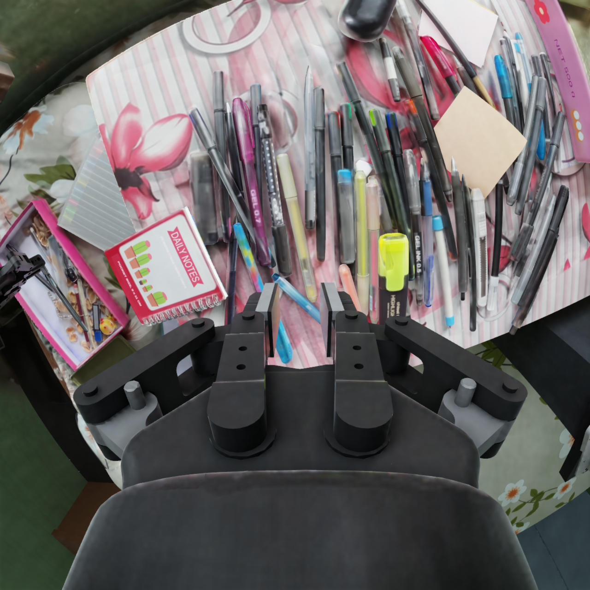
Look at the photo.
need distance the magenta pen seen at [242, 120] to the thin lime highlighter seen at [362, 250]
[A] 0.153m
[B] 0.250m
A
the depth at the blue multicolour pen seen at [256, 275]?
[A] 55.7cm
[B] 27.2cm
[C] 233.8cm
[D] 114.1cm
B
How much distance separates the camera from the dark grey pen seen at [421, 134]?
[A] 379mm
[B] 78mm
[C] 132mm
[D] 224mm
D
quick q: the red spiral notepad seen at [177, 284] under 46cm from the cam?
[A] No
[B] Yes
B
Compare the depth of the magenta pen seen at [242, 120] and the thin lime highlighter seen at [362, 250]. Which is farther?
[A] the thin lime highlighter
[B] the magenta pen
A
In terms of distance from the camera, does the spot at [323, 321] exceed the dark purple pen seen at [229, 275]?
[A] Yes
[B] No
B
